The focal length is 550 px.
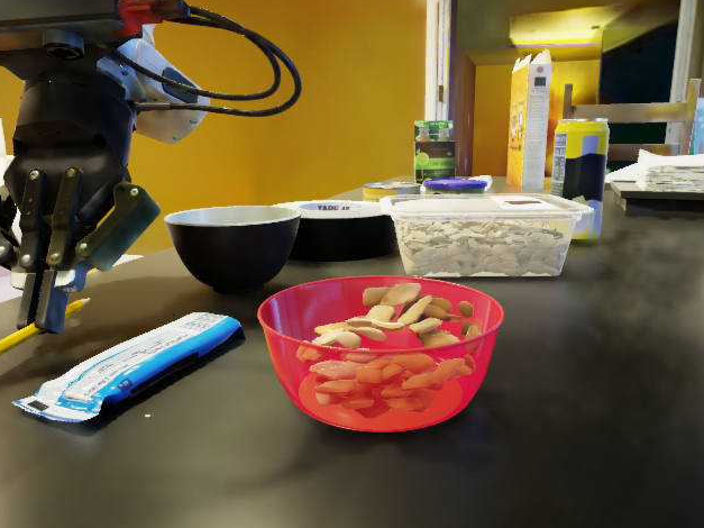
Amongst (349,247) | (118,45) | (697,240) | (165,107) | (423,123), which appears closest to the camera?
(118,45)

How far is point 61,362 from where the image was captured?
32.7 cm

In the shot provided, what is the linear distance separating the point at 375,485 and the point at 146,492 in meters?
0.086

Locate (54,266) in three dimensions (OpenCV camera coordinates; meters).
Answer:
(-0.189, 0.002, 0.348)

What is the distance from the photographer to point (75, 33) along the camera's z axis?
32.2 centimetres

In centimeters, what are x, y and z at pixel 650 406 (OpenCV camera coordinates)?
(14.4, 6.9, 26.4)

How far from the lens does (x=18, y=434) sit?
0.247 metres

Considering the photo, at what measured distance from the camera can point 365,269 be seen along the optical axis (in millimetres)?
547

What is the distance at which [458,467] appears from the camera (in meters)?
0.217

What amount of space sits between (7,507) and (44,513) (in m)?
0.016

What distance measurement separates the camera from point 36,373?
1.022 feet

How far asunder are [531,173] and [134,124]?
1078mm

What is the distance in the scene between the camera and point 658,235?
0.705m

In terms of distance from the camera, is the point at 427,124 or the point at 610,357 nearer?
the point at 610,357

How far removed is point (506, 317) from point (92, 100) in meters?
0.324

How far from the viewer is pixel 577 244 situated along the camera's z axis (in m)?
0.654

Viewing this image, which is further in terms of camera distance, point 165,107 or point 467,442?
point 165,107
